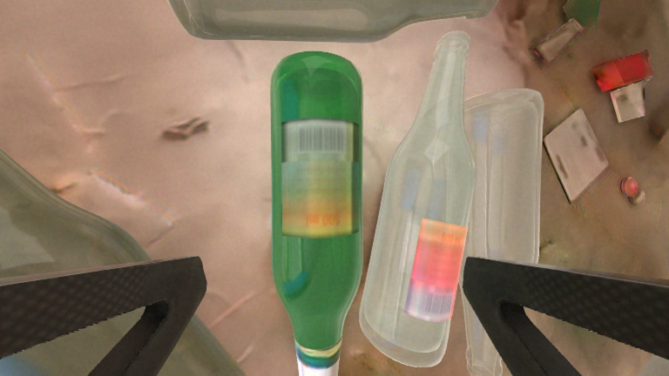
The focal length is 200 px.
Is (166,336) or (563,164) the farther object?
(563,164)

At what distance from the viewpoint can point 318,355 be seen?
139mm

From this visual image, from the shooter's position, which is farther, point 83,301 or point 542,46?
point 542,46

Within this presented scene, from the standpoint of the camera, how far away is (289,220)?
0.124 m

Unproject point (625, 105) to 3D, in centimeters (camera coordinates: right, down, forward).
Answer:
(43.1, -12.2, 29.2)

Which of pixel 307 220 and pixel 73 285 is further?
pixel 307 220

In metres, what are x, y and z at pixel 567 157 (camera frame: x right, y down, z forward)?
(0.319, -0.042, 0.270)

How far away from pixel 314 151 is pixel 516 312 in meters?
0.106

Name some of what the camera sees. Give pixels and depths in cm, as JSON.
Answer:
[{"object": "small rectangular block", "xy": [557, 39], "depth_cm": 24.8}, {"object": "green bottle", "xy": [300, 92], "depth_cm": 12.0}, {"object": "small beige block", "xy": [631, 108], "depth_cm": 29.4}, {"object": "red packet", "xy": [619, 69], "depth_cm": 26.2}, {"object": "clear bottle", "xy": [442, 195], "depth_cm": 14.3}]

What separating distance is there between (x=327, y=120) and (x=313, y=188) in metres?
0.042

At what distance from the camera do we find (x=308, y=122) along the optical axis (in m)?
0.119

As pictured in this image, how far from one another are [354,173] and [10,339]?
12.3 centimetres

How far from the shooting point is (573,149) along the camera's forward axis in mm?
272

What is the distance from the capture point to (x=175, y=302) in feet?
0.179

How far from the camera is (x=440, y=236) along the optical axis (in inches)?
5.57

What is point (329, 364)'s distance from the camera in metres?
0.143

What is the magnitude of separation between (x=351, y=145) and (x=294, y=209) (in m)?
0.055

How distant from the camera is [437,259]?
14.1cm
